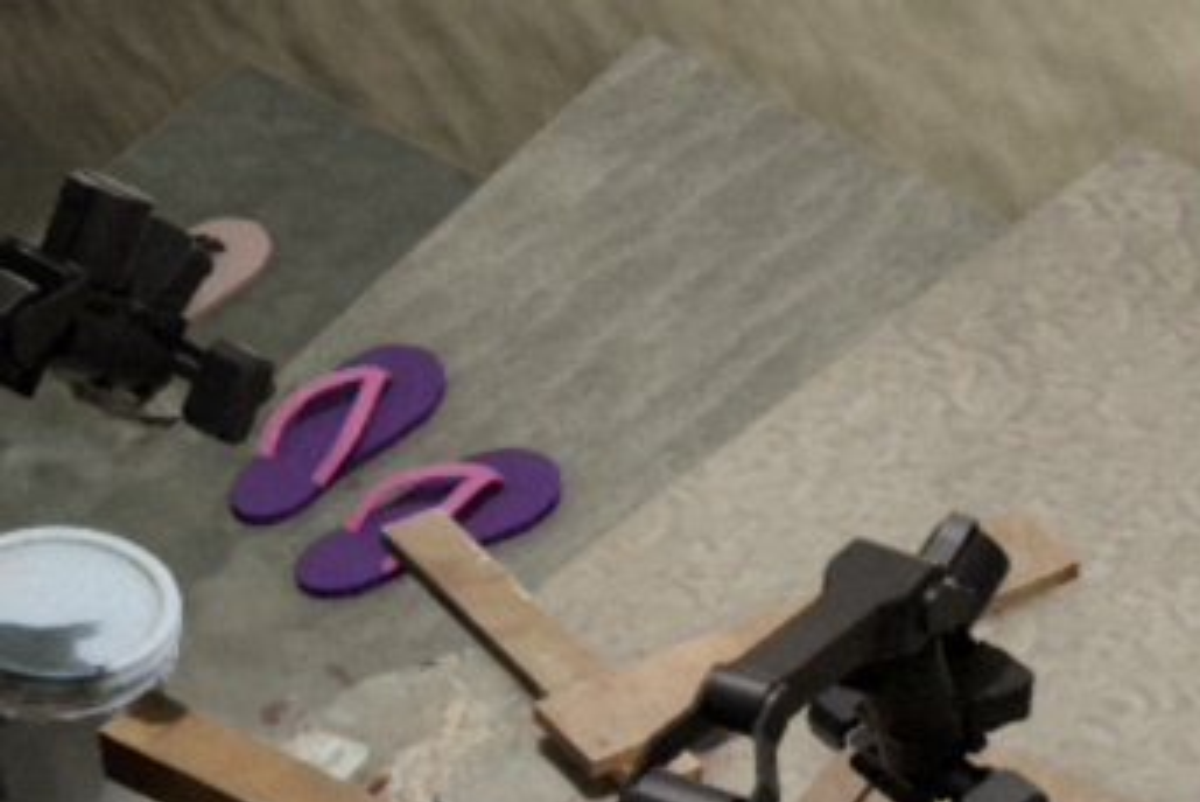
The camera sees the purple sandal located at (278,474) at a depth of 4.5 metres.
